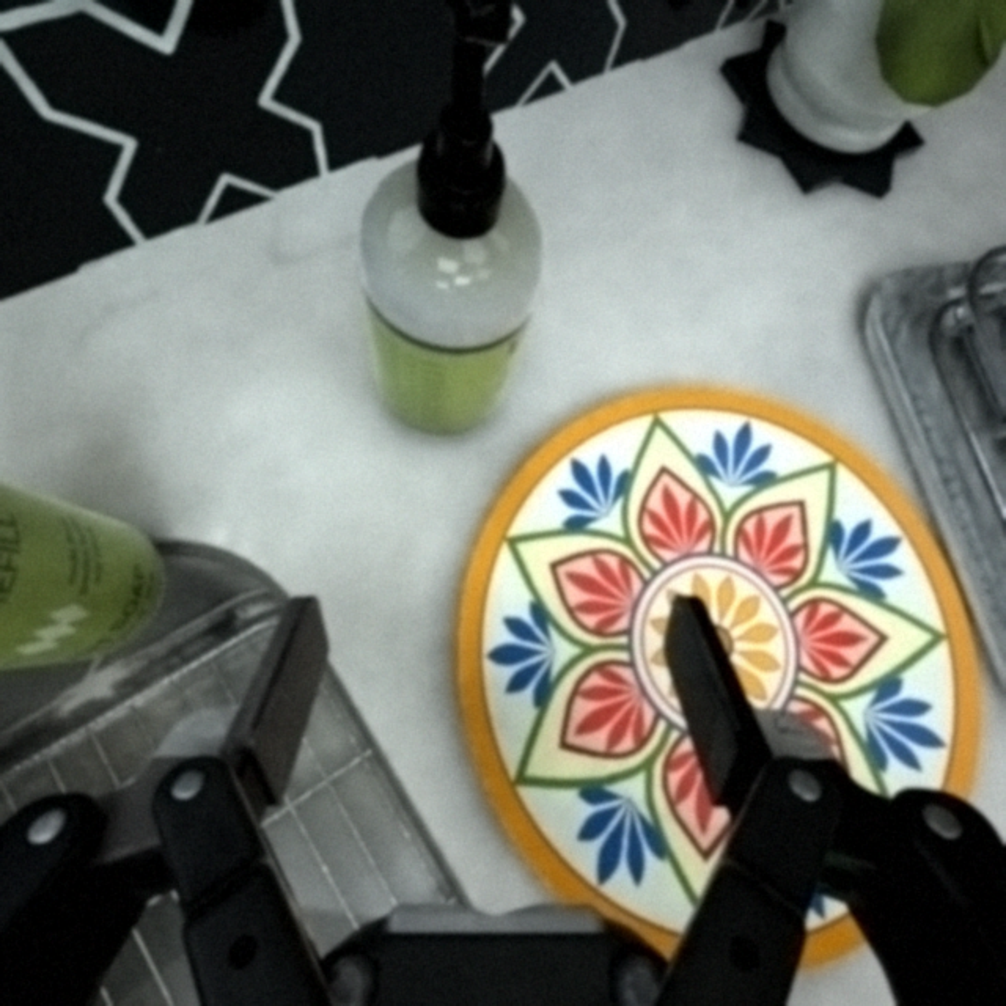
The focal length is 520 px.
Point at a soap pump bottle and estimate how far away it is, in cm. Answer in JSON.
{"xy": [418, 285], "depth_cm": 16.6}
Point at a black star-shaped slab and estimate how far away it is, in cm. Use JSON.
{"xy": [756, 128], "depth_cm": 36.0}
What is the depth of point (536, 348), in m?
0.301
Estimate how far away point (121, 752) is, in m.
0.439
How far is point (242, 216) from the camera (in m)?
0.291
